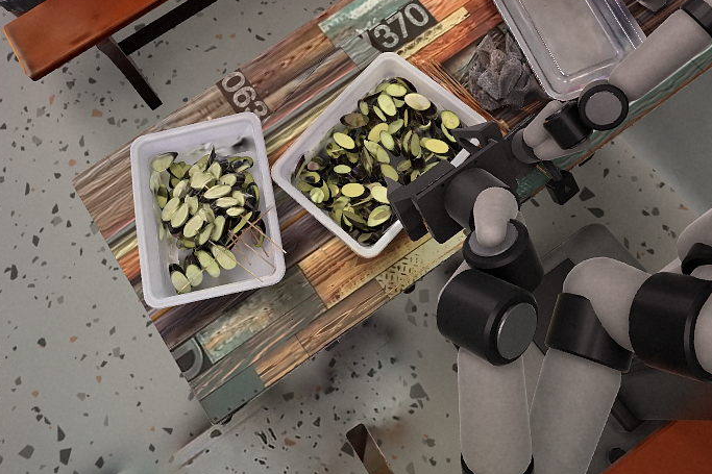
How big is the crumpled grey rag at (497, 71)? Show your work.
True span ~ 11.1 cm
Endpoints: (469, 71), (529, 71)
Span in the image = 529 - 469 = 60 px
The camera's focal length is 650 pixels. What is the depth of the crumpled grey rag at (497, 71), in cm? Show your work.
Depth = focal length * true span / span in the image = 650 * 11.1 / 60 = 120.2 cm
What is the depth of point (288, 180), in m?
1.163
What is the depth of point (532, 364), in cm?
153.8
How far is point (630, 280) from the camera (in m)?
0.662
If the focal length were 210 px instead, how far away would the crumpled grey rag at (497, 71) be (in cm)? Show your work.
Depth = focal length * true span / span in the image = 210 * 11.1 / 60 = 38.9 cm
